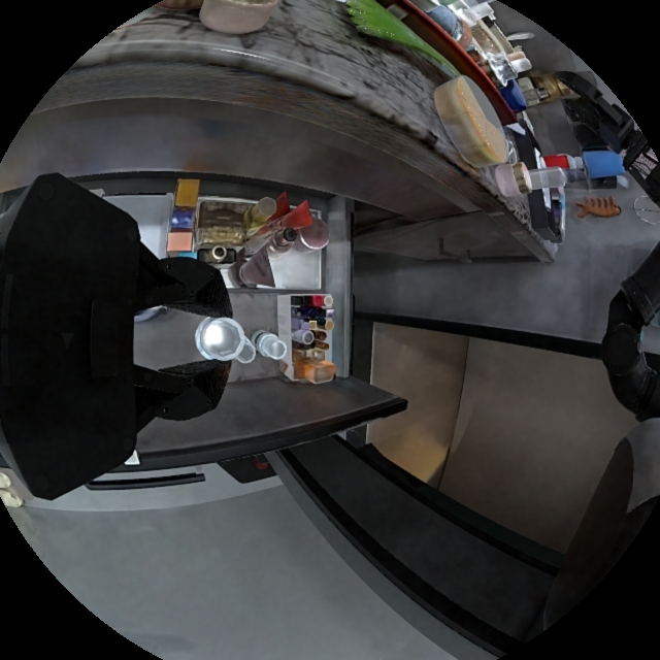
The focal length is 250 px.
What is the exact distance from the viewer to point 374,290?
1.00 m

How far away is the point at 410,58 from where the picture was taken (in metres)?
0.12

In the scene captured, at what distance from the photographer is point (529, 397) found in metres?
1.37

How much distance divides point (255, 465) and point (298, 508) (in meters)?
0.44

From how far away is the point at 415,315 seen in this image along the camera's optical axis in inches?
33.04

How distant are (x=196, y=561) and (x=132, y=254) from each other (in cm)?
107.0

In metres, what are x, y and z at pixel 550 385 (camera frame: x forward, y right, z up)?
(1.237, 1.483, -0.372)

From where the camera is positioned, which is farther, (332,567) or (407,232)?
(332,567)

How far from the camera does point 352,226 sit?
479mm

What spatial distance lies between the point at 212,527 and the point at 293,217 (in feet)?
3.71

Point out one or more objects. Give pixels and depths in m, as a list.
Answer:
- green plastic comb (446,66): 0.110 m

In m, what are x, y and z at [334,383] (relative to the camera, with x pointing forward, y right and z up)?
(0.502, 0.009, -0.106)

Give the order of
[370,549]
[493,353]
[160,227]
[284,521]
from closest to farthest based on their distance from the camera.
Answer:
[370,549]
[160,227]
[284,521]
[493,353]

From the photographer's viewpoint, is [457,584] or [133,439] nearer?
[133,439]

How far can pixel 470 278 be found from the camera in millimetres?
647

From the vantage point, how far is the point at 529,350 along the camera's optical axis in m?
1.38

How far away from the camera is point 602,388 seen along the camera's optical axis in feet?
2.94

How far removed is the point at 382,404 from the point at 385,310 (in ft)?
2.01
